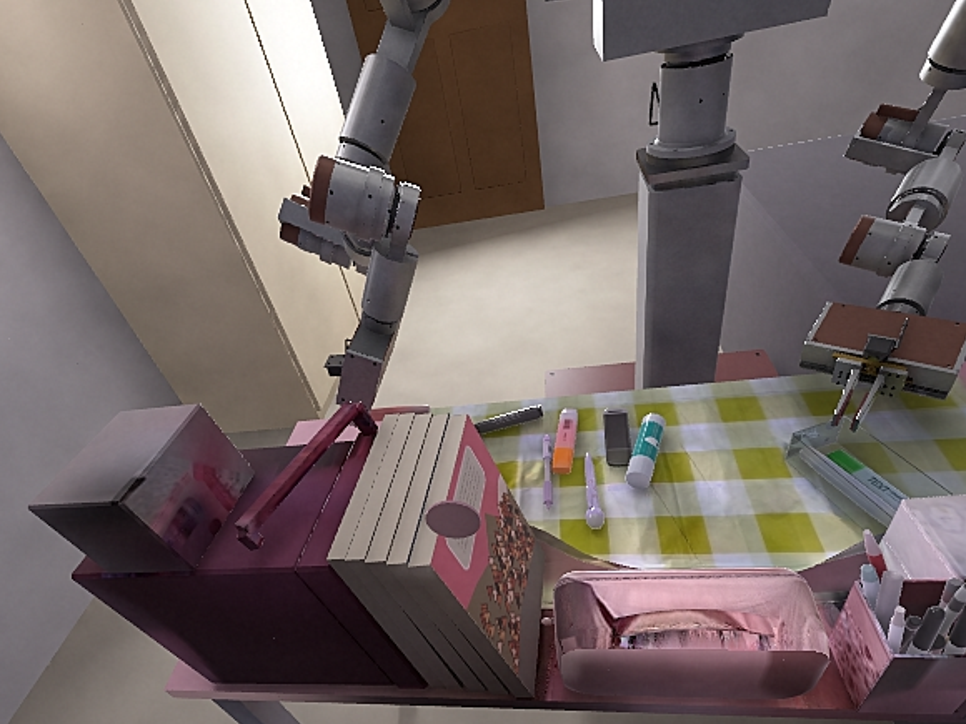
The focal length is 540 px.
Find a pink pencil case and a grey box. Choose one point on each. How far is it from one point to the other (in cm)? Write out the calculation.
Pink pencil case: at (735, 606), depth ≈ 43.8 cm
Grey box: at (180, 483), depth ≈ 42.6 cm
Difference in the image plane ≈ 45.2 cm
Depth difference = 43.8 - 42.6 = 1.2 cm
Straight-line distance = √(difference in the image plane² + depth difference²) = √(45.2² + 1.2²) = 45.2 cm
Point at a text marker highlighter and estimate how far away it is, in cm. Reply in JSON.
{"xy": [873, 478], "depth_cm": 59.7}
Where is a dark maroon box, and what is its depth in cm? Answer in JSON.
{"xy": [292, 545], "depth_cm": 43.2}
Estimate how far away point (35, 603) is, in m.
1.483
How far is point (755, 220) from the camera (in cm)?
152.4
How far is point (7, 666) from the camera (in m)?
1.399
